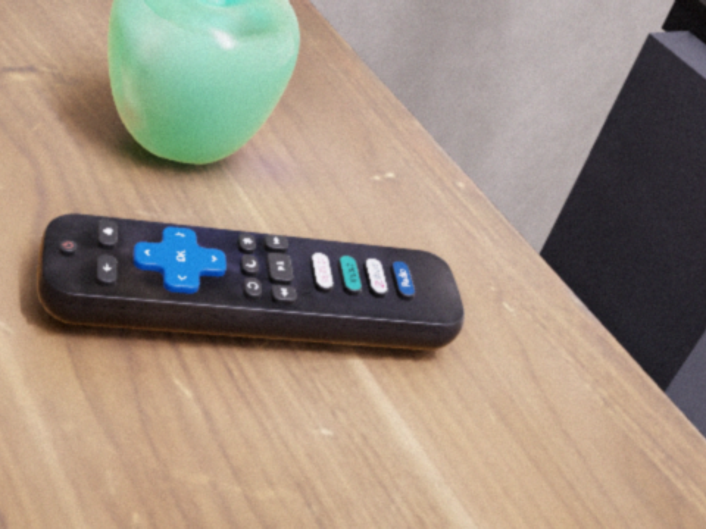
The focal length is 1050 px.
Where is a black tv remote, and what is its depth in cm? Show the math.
Position in the image: (203, 291)
Edges: (38, 265), (461, 298)
Span in pixels = √((461 − 38)² + (298 − 265)²) = 424 px
Physical span ≈ 14.0 cm
Distance from the camera = focal length × physical span / span in pixels = 1050 × 14.0 / 424 = 34.7 cm
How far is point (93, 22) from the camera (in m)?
0.470
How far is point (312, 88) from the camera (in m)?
0.482
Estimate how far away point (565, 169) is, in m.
1.518
